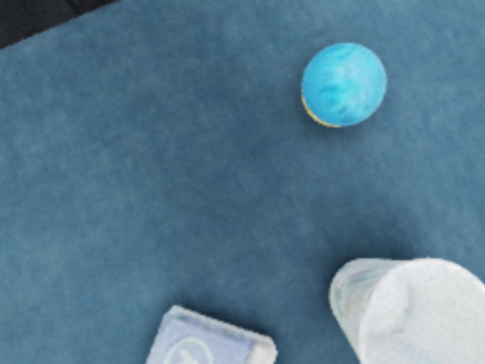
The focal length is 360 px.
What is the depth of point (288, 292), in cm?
25.2
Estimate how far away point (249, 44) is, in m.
0.270
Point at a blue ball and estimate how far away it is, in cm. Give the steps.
Position in the image: (356, 92)
Endpoints: (301, 84), (385, 84)
Apparent size = 385 − 301 = 84 px
Physical size ≈ 4.9 cm
Distance from the camera = focal length × physical size / apparent size = 360 × 4.9 / 84 = 21.0 cm
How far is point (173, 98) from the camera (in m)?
0.266
